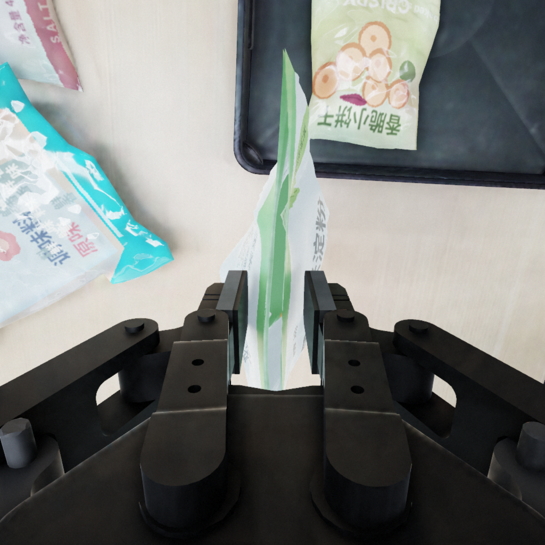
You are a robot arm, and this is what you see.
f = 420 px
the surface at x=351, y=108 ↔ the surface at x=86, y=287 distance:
28.2 centimeters
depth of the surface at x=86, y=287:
39.6 centimeters
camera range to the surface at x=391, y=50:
29.6 centimeters
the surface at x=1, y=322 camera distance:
37.6 centimeters
